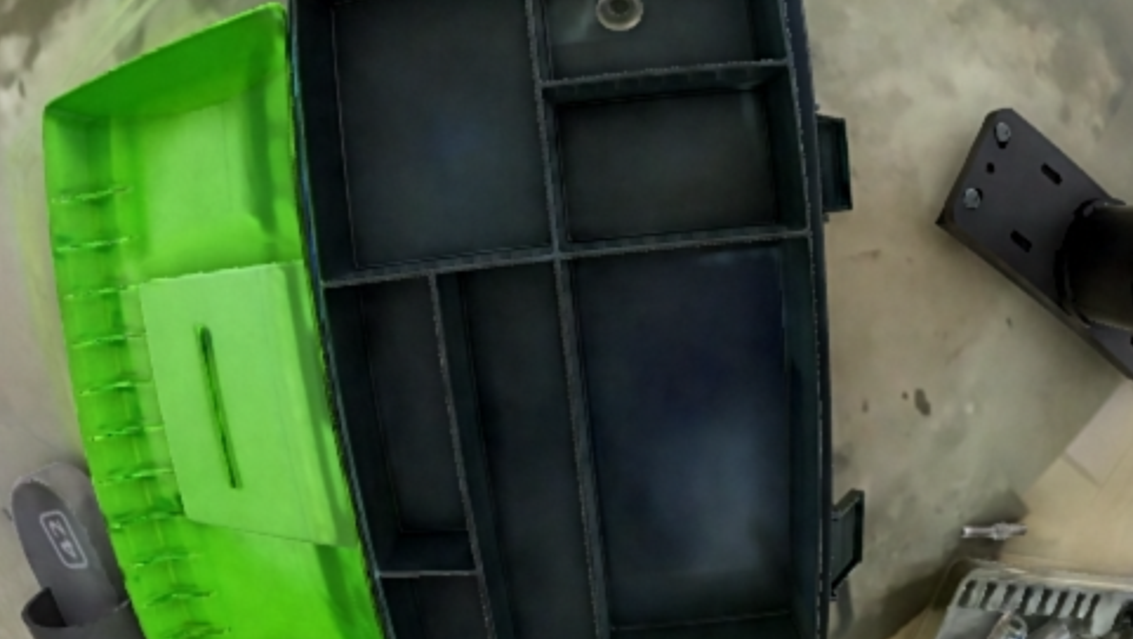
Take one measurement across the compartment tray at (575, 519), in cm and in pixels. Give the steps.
Physical span: about 19.1 cm
Edge pixels: (332, 378), (816, 324)
Span in the image = sqrt((816 - 332)^2 + (378 - 324)^2) = 487 px
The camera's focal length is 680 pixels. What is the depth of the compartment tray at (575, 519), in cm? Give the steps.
Depth = focal length * physical span / span in the image = 680 * 19.1 / 487 = 26.7 cm
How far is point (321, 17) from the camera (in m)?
0.257
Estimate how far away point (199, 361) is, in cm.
32.9
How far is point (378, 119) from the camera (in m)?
0.271
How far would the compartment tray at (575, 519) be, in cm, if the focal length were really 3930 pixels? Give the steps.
Depth = focal length * physical span / span in the image = 3930 * 19.1 / 487 = 154.1 cm
